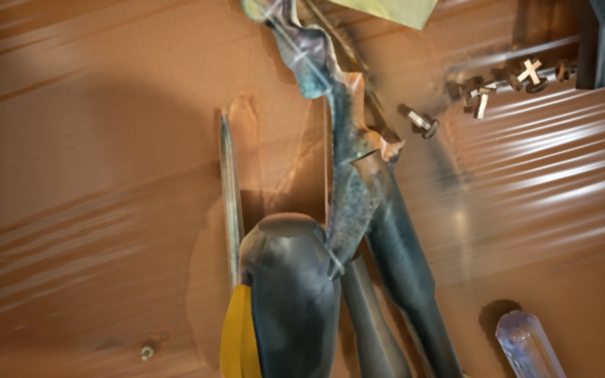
The small purple screwdriver at (522, 333) is at a depth of 147 millimetres.
Measured from the camera, the small metal hardware at (527, 72) is 132 millimetres away.
By my estimate, pixel (326, 352) is 136 millimetres from the camera.
Measured from the camera, pixel (227, 216) is 142 millimetres away.
The distance from the camera to pixel (300, 315) is 127 millimetres.
Straight-line distance, the small metal hardware at (527, 72) to the small purple screwdriver at (522, 333): 67 millimetres.
